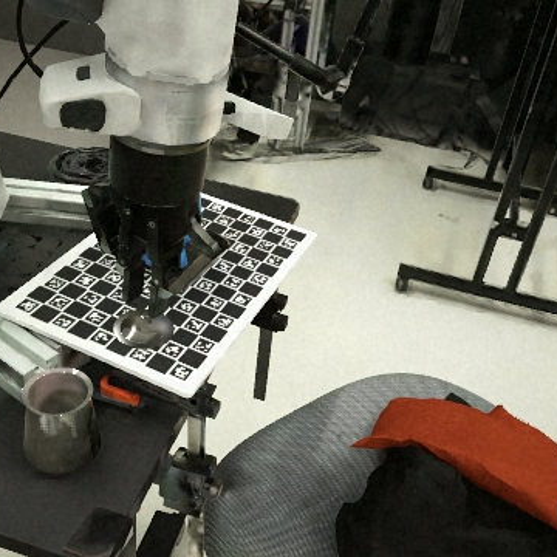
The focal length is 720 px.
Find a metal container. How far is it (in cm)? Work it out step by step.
Pixel: (68, 421)
Edges: (59, 368), (62, 474)
Size in pixels = sqrt((62 - 59)^2 + (474 - 368)^2) = 106 px
Physical size: about 8.5 cm
Depth = focal length * physical size / size in pixels = 720 * 8.5 / 106 = 57.7 cm
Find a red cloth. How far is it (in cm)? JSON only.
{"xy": [502, 461], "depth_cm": 74.4}
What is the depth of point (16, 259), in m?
0.81
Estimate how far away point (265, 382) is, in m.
0.94
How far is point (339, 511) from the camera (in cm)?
82.9
